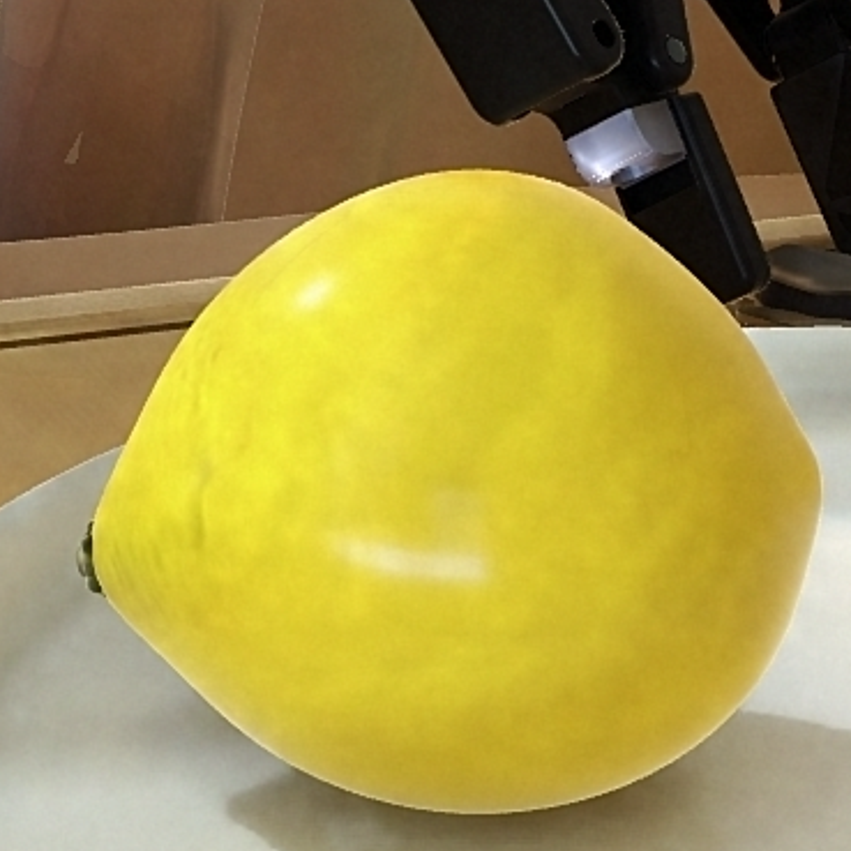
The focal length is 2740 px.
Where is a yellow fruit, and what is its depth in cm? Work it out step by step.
Pixel: (522, 496)
Endpoints: (225, 288), (717, 726)
Size in the image = √((717 - 225)² + (726 - 288)²) = 659 px
True size ≈ 7.2 cm
Depth = focal length × true size / size in the image = 2740 × 7.2 / 659 = 29.9 cm
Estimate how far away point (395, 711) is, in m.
0.289
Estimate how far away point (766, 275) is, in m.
0.490
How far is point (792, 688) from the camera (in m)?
0.350
